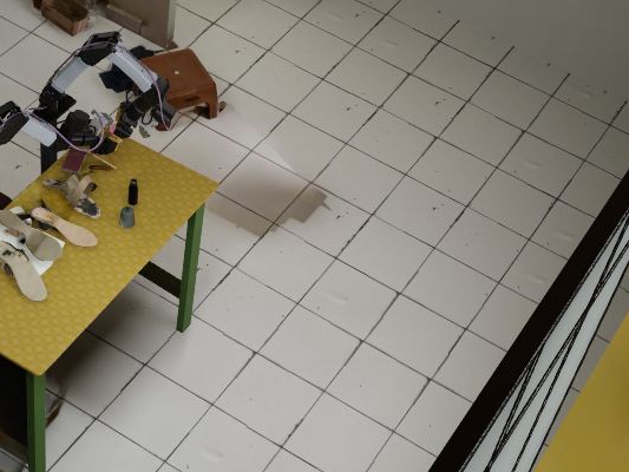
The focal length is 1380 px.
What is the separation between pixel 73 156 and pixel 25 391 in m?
0.862

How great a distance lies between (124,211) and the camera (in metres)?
4.464

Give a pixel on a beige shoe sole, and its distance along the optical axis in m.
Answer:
[0,251], 4.297 m

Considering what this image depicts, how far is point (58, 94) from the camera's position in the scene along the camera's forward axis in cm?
467.2

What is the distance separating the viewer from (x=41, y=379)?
4.210m

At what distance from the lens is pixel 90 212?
177.78 inches

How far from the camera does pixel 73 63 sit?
4.563m

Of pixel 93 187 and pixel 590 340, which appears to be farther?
pixel 93 187

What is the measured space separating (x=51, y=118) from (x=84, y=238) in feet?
1.808

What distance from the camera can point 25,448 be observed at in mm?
4513

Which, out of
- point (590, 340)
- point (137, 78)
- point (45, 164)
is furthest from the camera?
point (45, 164)

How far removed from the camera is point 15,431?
445.8cm

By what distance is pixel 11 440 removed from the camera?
452.6cm

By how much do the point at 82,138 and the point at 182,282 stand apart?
69.4 centimetres

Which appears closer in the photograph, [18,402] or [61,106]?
[18,402]

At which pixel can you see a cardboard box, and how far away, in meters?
[67,21], 6.184 meters

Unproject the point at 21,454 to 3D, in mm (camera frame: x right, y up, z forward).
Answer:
(-959, -717, 4504)

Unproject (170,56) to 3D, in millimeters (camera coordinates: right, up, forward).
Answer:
(-622, 777, 5944)

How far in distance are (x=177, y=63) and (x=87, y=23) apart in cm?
59.5
